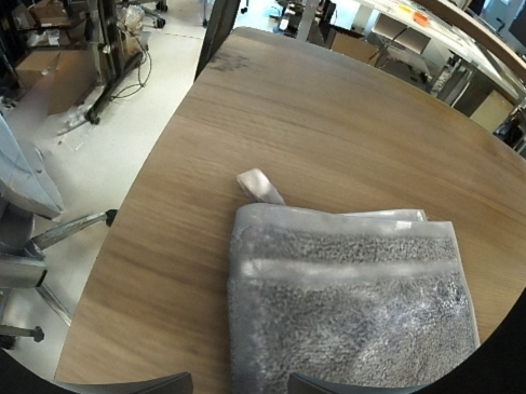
The TCP must translate sideways to align with the surface at column 279, row 361, by two centimetres right.
The distance from the fingertips to the surface at column 322, row 284 is six centimetres.
The horizontal and vertical correction to target the surface at column 261, row 40 is two centimetres right and twenty-two centimetres up.
Along the gripper's pointing direction, the surface at column 261, row 40 lies ahead of the fingertips by twenty-three centimetres.
The axial distance from the jaws to the surface at column 279, row 361 is one centimetre.
